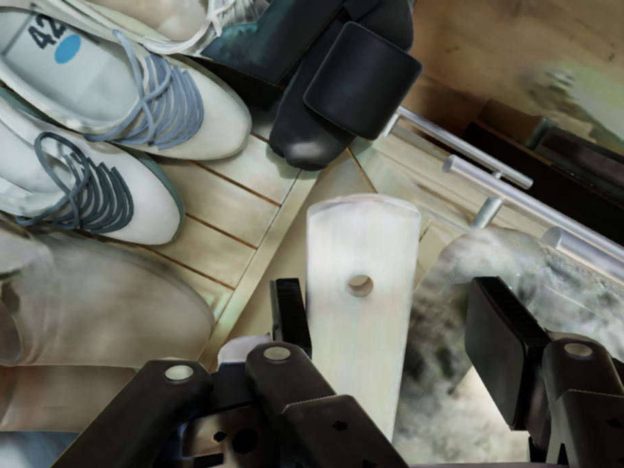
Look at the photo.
Measured sideways from the fingers, the position of the white trainer near (x=33, y=60) is 210 mm to the left.
The z-distance from the camera to the surface at (x=330, y=22) is 487 mm.
From the end effector fingertips to the surface at (x=21, y=208) it is 424 mm.
In the gripper's forward direction, the gap from the tips to the white trainer near (x=33, y=60) measures 385 mm.
In my own camera frame, to point at the white trainer near (x=33, y=60) I have to go up.
In the wrist camera frame, the gripper points at the surface at (x=330, y=22) by going up.
